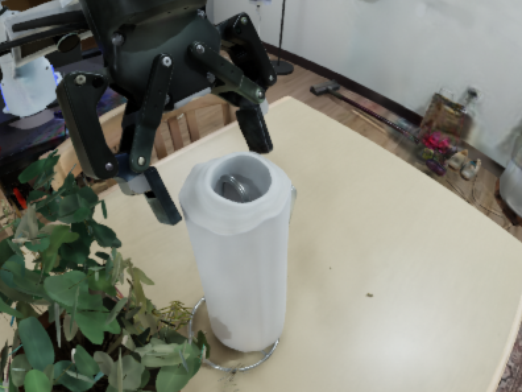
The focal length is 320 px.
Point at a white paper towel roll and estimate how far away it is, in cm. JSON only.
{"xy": [255, 310], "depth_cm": 27.7}
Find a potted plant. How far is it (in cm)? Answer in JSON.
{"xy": [127, 364], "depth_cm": 21.6}
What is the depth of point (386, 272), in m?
0.474
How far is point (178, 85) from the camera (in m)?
0.181
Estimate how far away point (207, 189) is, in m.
0.198
